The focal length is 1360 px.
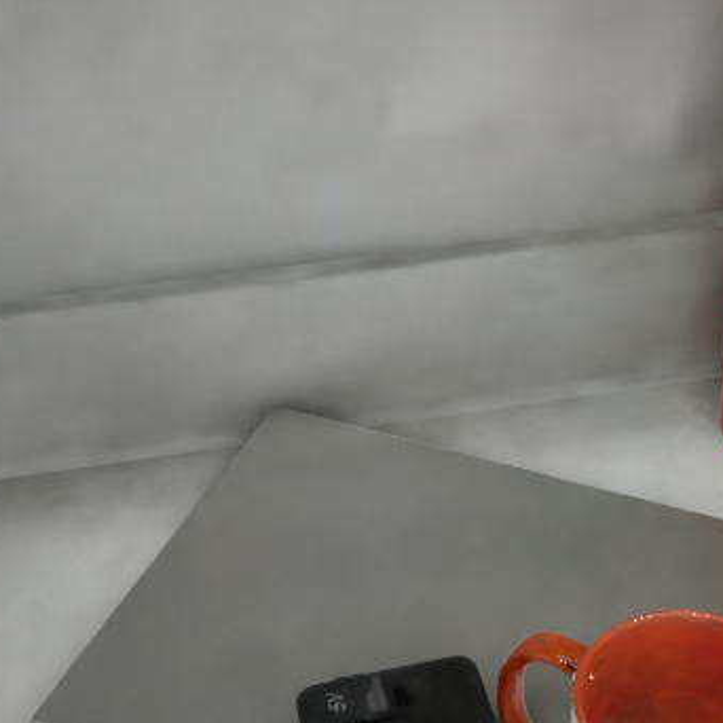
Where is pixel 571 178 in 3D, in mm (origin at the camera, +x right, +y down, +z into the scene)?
(111, -97, 716)

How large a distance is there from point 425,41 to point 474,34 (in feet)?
0.079

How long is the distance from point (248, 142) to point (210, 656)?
0.249 meters

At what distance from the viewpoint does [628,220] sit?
73.8 centimetres

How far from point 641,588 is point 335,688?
167mm

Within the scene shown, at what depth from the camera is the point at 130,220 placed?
0.696 m

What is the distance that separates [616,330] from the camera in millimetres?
765

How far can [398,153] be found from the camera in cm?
69.3

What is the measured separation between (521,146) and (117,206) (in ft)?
0.682

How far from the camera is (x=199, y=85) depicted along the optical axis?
2.152ft

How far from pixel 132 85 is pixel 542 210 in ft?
0.737

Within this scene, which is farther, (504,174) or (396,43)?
(504,174)

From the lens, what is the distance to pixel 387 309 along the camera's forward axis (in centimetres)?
73.4

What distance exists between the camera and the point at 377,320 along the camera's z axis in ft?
2.419

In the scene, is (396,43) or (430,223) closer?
(396,43)

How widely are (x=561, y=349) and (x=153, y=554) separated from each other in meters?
0.252

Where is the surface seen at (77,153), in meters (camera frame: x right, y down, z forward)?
(-0.138, -0.102, 0.669)

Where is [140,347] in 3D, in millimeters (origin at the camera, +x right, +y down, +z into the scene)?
(-117, -7, 727)

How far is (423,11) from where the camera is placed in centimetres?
64.8

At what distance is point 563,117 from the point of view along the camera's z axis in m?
0.693
